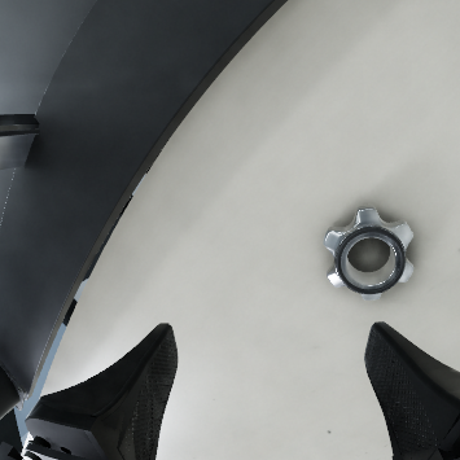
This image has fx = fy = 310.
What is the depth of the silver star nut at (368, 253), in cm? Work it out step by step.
Actual size ~ 4.0 cm
Opposite edges: (351, 290), (383, 221)
Size in pixels = sqrt((383 - 351)**2 + (290 - 221)**2) = 76 px
Distance from the camera = focal length * actual size / size in pixels = 310 * 4.0 / 76 = 16.3 cm
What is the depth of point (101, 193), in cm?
16.7
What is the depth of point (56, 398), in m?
0.062
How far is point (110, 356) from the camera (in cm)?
25.6
